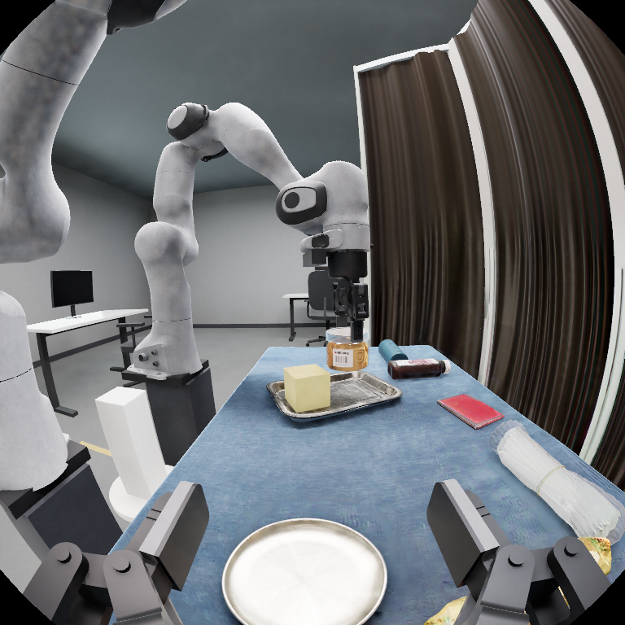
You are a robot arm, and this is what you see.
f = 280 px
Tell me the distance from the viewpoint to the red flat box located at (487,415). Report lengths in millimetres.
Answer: Roughly 407 millimetres
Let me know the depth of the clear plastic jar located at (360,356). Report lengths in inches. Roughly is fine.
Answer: Roughly 20 inches
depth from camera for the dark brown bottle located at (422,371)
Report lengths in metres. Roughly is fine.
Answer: Roughly 0.63 metres
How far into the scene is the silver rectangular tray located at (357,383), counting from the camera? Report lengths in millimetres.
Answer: Roughly 630 millimetres
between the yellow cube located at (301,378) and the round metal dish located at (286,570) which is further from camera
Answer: The yellow cube
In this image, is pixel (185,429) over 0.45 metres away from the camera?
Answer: Yes
